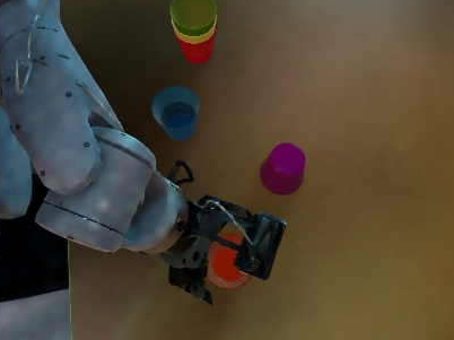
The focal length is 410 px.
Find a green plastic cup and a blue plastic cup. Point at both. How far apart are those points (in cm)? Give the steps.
Green plastic cup: pixel (198, 17), depth ≈ 74.2 cm
Blue plastic cup: pixel (180, 123), depth ≈ 70.0 cm
Gap in the image plane ≈ 19.9 cm
Depth gap = 74.2 − 70.0 = 4.2 cm
Straight-line distance = √(gap in the image plane² + depth gap²) = √(19.9² + 4.2²) = 20.3 cm
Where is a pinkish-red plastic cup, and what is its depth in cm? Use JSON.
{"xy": [193, 54], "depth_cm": 74.6}
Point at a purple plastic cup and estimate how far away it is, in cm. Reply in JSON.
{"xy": [282, 166], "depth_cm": 63.5}
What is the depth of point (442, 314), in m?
0.647
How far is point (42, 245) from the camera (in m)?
1.102
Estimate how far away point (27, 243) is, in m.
1.083
